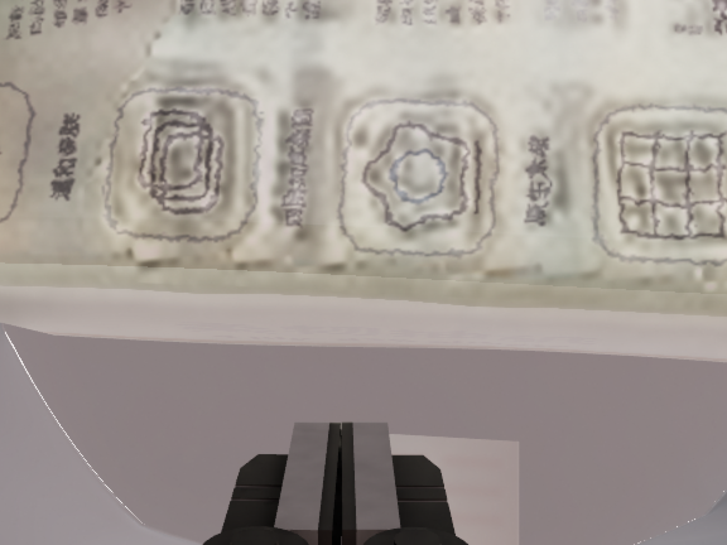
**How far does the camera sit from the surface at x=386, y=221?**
Approximately 23.1 centimetres.

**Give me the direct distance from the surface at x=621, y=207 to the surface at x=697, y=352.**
Around 13.6 centimetres.

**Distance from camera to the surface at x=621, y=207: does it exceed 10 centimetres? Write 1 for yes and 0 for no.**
1

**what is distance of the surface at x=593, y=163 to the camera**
The surface at x=593, y=163 sits about 23.0 centimetres away.

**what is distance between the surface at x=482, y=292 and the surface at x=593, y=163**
About 3.6 centimetres apart.

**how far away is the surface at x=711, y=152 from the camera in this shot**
That's 22.9 centimetres.

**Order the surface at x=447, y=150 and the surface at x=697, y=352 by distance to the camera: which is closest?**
It's the surface at x=447, y=150.

